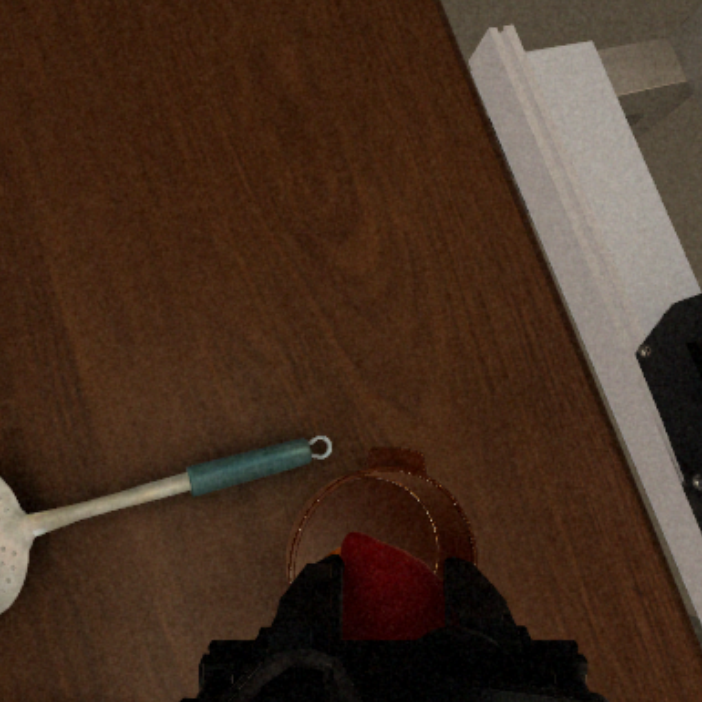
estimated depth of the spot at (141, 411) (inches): 10.5
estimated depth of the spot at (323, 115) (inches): 12.7
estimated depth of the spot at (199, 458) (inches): 10.6
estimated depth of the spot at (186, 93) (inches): 12.0
